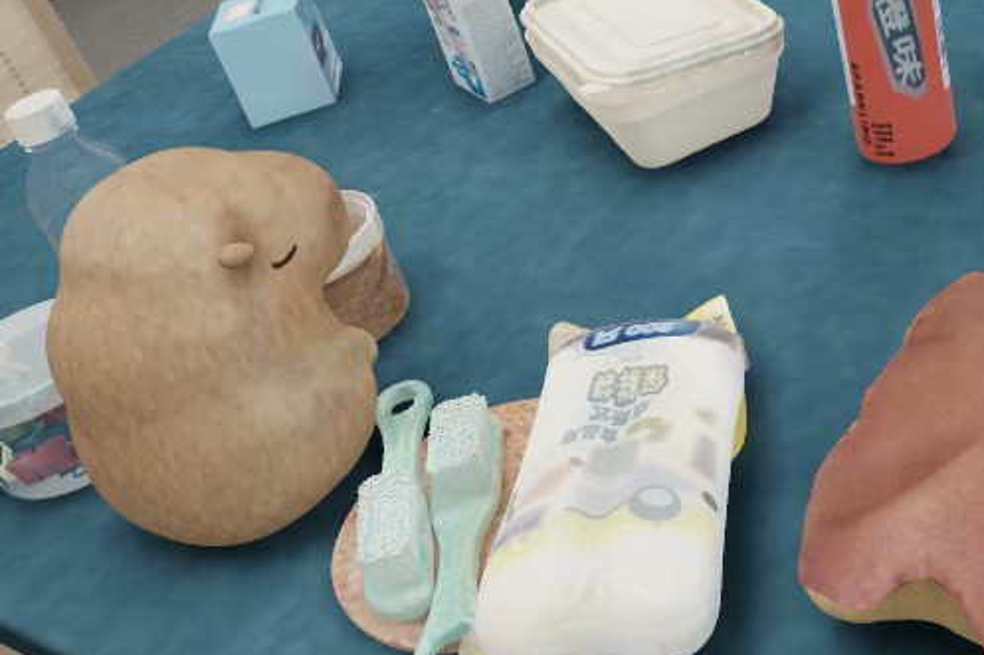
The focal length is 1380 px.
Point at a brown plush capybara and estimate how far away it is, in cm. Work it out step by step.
Location: (224, 418)
Edges: (167, 150), (253, 540)
Apparent size = √((253 - 167)² + (540 - 150)²) = 399 px
True size ≈ 18.5 cm
Depth = focal length · true size / apparent size = 1380 · 18.5 / 399 = 64.0 cm
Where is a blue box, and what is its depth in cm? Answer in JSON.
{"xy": [266, 36], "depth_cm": 106.5}
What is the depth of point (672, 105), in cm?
82.5
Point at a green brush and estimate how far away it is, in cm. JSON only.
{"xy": [408, 588], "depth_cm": 59.1}
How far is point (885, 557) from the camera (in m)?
0.441
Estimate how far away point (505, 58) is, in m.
1.006
